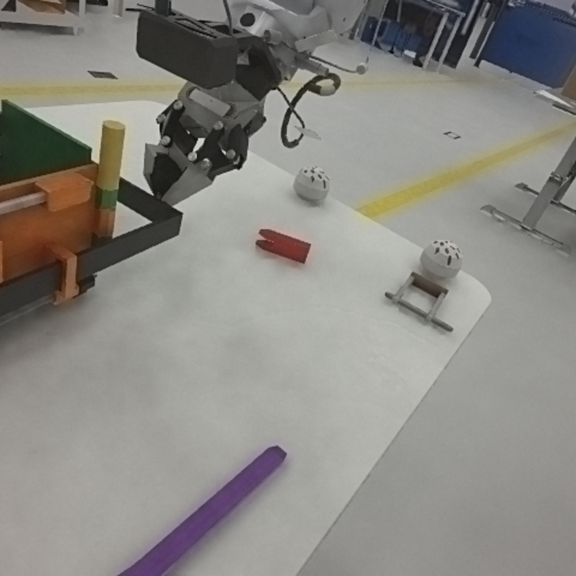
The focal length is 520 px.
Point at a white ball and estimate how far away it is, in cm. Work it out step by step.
Position in the image: (448, 261)
Opposite edges: (423, 250), (460, 269)
Span in pixels = sqrt((460 - 423)^2 + (269 - 250)^2) = 42 px
Real span: about 4.7 cm
Distance from the camera = focal length * real span / span in pixels = 520 * 4.7 / 42 = 58.2 cm
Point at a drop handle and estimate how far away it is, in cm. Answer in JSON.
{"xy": [413, 279], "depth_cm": 56.5}
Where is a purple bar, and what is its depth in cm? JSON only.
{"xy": [149, 565], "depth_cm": 25.2}
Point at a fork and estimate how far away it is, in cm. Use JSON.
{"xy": [280, 247], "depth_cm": 53.8}
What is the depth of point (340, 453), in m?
0.354
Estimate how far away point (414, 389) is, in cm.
43.2
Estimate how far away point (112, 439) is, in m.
0.312
